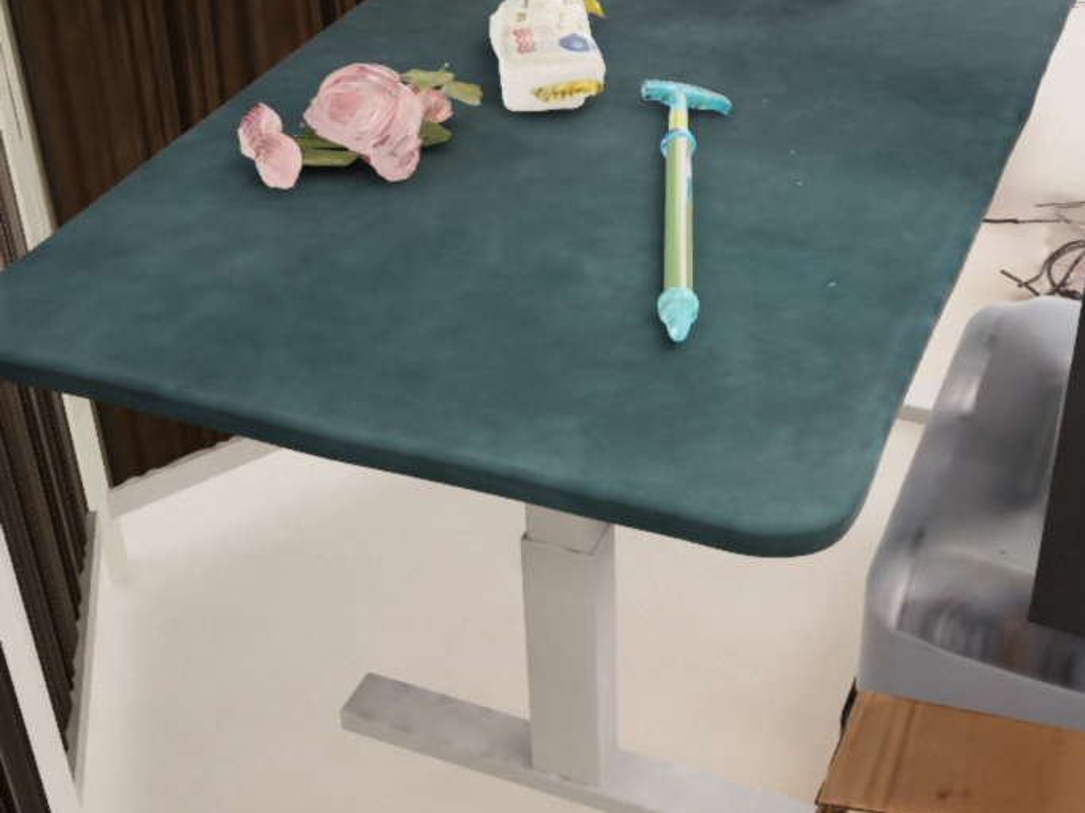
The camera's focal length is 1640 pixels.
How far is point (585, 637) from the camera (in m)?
1.654
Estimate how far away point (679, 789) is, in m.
1.768
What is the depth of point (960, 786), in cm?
131.5
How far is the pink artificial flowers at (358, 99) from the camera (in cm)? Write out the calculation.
True size ≈ 8.9 cm
Opposite edges: (356, 63), (363, 160)
Size in pixels = √((363 − 356)² + (160 − 63)²) = 97 px
Depth = focal length × true size / size in pixels = 1640 × 8.9 / 97 = 150.5 cm
